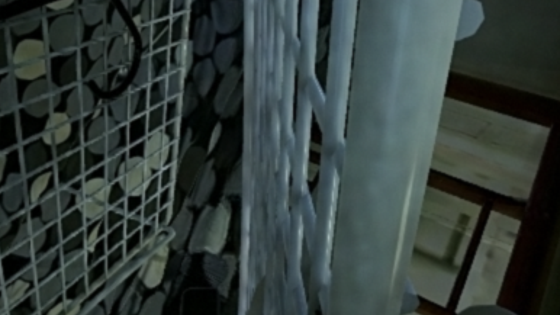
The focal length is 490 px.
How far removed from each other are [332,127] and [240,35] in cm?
78.5

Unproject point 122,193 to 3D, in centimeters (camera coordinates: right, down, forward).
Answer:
(-22.6, 5.2, 67.5)

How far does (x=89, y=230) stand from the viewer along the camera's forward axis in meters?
0.629

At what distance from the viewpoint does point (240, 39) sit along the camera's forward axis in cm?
82.6

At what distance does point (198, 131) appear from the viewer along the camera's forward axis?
2.584 feet

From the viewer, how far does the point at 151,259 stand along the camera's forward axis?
81.3 cm

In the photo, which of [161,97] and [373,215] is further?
[161,97]

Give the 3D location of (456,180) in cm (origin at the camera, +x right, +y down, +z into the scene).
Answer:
(49.7, 6.3, 148.0)

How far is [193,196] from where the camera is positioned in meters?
0.895

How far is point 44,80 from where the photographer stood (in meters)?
0.484

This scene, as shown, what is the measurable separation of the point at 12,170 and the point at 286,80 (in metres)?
0.470

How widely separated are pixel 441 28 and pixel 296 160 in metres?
0.073

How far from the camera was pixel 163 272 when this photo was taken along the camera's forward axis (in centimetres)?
83.8

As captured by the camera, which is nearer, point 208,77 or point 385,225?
point 385,225

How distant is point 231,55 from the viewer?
80.4 centimetres

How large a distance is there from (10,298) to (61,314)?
192 mm

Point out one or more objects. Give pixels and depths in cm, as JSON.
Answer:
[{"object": "wire shelf", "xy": [395, 116], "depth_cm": 3.5}]

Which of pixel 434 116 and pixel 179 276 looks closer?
pixel 434 116
